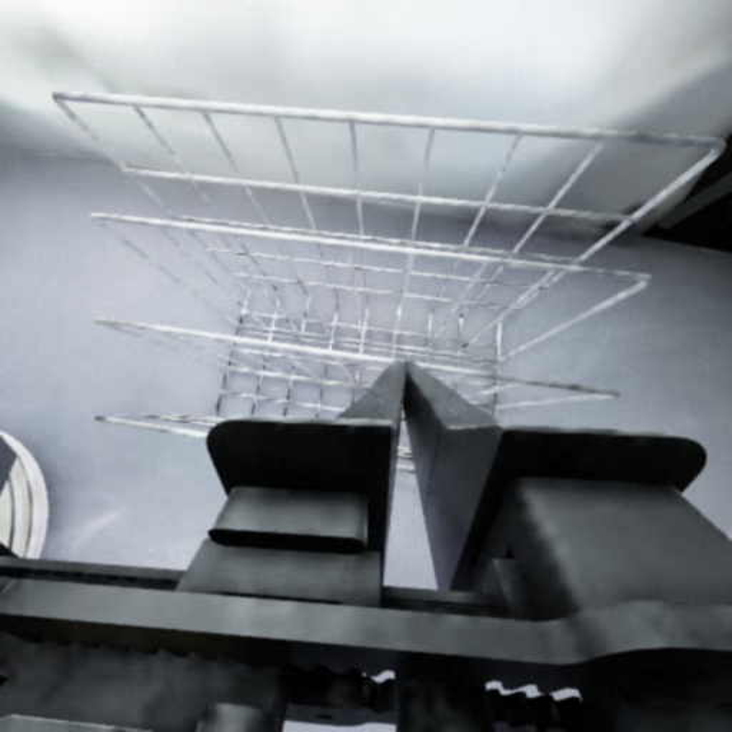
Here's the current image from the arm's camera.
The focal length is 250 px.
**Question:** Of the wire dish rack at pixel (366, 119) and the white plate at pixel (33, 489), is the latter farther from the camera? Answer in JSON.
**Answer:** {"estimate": true}

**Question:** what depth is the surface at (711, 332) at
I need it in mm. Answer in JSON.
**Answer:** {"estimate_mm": 222}

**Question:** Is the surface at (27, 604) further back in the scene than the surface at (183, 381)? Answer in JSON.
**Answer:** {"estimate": false}

